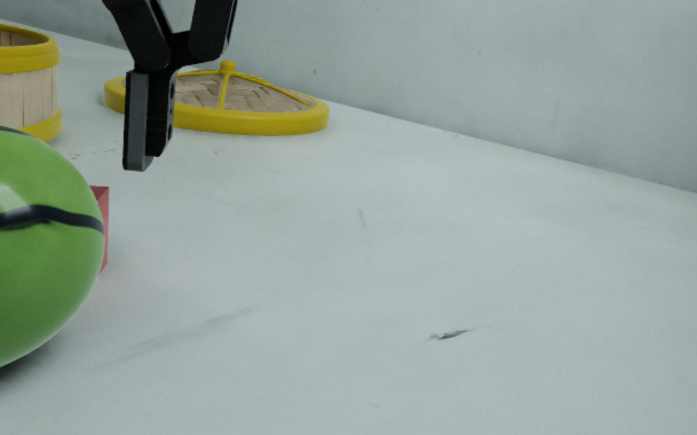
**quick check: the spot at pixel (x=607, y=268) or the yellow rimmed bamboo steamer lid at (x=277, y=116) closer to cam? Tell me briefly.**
I'd say the spot at pixel (x=607, y=268).

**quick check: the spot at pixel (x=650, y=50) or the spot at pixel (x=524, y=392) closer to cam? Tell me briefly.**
I'd say the spot at pixel (x=524, y=392).

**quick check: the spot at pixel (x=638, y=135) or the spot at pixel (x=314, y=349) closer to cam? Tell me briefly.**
I'd say the spot at pixel (x=314, y=349).

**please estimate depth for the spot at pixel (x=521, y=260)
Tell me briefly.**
I'd say 32.6 cm.

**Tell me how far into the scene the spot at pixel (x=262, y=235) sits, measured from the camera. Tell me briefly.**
It's 32.1 cm away.

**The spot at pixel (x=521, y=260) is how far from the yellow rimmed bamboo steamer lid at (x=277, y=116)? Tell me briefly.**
The distance is about 29.5 cm.

